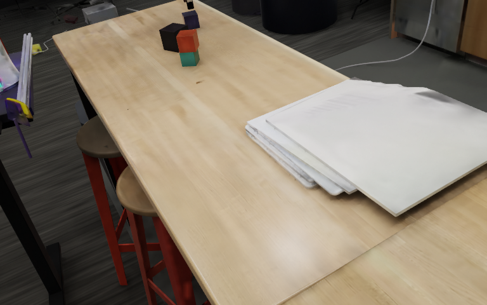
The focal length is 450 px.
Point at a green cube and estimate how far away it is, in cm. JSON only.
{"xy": [192, 59], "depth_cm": 133.0}
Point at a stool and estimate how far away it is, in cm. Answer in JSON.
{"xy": [94, 136], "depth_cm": 164.6}
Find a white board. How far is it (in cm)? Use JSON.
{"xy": [328, 187], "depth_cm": 79.3}
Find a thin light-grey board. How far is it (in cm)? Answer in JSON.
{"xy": [310, 186], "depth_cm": 82.7}
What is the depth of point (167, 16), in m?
1.758
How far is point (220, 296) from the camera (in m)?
0.665
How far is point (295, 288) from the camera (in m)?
0.660
